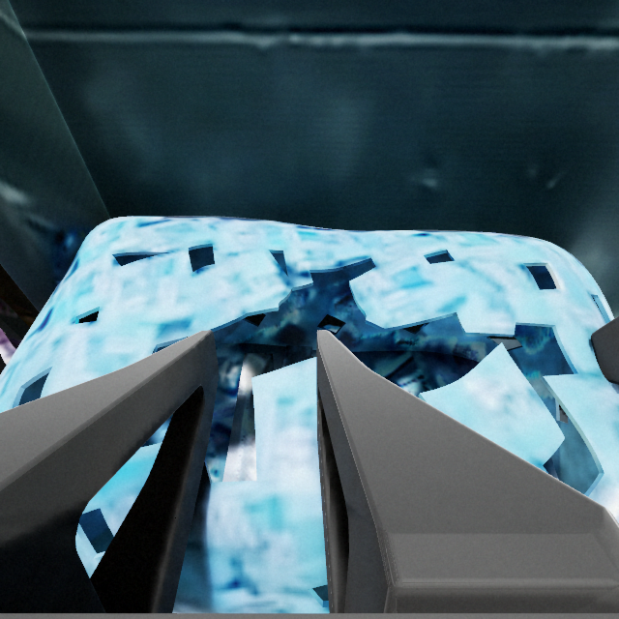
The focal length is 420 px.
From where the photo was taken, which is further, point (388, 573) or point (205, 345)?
point (205, 345)

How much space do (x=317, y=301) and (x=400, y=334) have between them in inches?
2.14

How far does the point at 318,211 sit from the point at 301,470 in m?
0.129

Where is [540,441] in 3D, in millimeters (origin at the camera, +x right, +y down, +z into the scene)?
(60, 34, 110)

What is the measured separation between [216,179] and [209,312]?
7.9cm

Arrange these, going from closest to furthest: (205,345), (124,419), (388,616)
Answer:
1. (388,616)
2. (124,419)
3. (205,345)

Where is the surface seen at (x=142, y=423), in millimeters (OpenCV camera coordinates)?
(-25, 17, 63)

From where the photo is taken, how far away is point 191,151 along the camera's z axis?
179mm

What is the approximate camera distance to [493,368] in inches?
4.76

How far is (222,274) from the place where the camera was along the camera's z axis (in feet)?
0.497

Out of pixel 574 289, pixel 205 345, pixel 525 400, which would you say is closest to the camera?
pixel 205 345

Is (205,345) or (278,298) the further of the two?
(278,298)

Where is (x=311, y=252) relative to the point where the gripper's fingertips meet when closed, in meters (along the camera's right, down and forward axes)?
(0.012, -0.032, 0.053)

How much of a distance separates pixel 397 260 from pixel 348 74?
0.069m

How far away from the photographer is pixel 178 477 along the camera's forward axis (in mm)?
84

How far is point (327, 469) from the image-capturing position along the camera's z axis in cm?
8.5

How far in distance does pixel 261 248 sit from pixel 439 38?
0.093 m

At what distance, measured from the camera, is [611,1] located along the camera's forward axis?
12.8cm

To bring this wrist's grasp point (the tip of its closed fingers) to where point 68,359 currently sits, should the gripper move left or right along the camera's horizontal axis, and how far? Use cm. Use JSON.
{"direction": "left", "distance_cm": 6.2}

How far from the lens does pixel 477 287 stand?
0.138 m

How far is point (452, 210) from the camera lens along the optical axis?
0.627 feet

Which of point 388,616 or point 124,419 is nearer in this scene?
point 388,616

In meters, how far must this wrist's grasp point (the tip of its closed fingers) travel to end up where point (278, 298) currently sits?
0.038

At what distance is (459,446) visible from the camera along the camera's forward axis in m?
0.043

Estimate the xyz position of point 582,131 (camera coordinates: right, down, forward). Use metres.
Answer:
(0.103, -0.067, 0.159)

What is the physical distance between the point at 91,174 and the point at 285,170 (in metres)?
0.090

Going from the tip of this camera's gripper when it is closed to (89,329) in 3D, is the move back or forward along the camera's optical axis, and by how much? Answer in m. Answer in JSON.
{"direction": "forward", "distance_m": 0.028}
